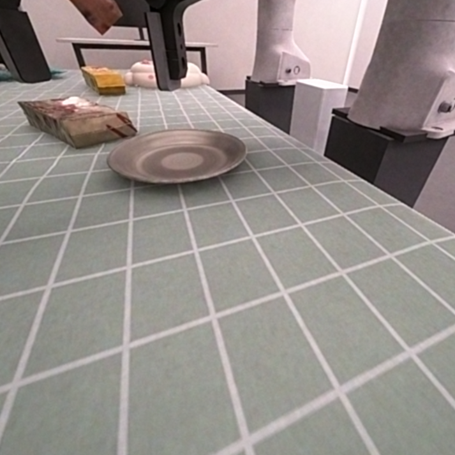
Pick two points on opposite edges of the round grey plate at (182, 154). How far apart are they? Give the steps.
True size ~ 13.7 cm
Opposite edges: (106, 159), (246, 151)
Apparent size = sqrt((246 - 106)**2 + (159 - 151)**2) = 140 px
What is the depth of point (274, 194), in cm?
21.2
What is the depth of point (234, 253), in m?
0.15
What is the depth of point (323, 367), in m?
0.10
